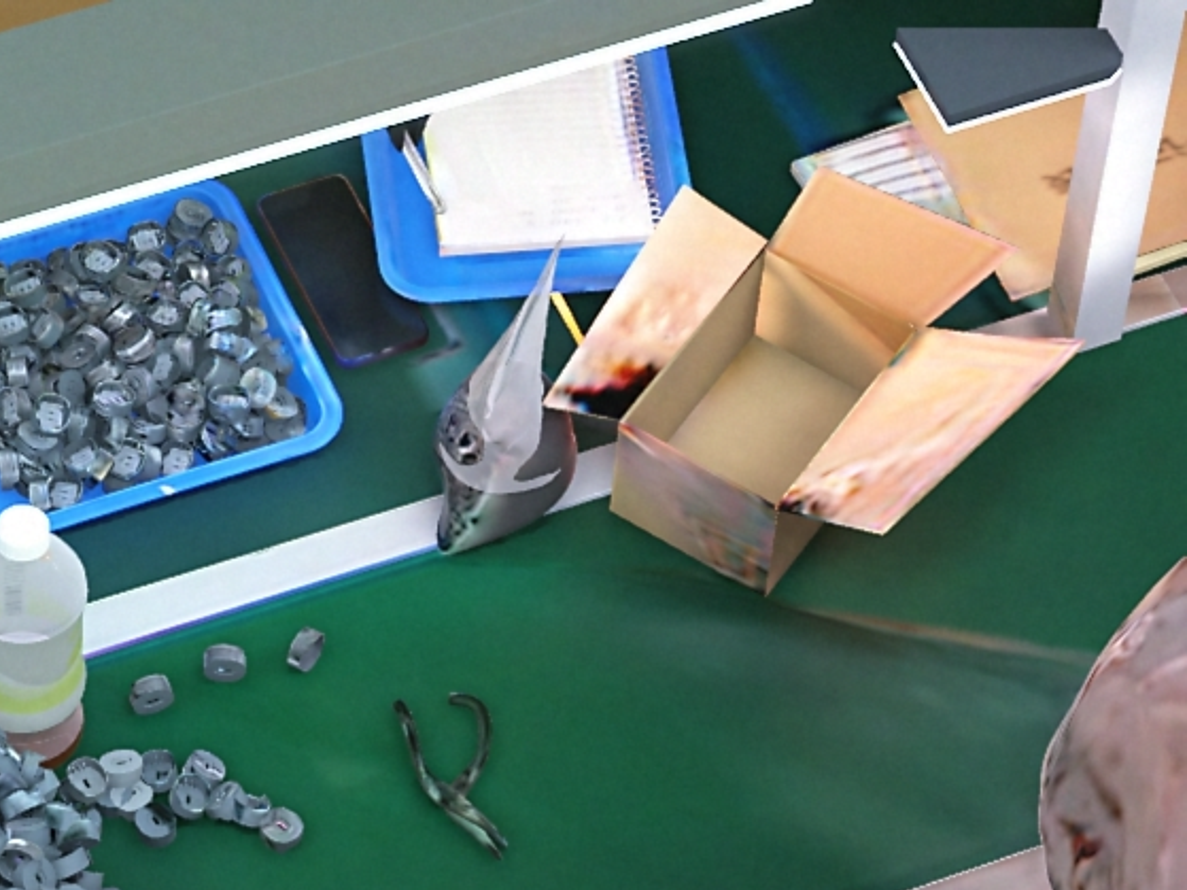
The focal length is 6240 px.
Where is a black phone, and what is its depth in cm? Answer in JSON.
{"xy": [321, 249], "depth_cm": 437.6}
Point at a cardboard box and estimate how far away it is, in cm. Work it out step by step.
Position in the image: (805, 347)
Endpoints: (618, 516), (939, 214)
Size in the image = √((939 − 618)² + (516 − 214)²) = 441 px
Real size ≈ 29.7 cm
Distance = focal length × real size ÷ size in the image = 6240 × 29.7 ÷ 441 = 420.2 cm
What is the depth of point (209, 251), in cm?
436.2
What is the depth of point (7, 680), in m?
4.024
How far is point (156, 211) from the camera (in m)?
4.384
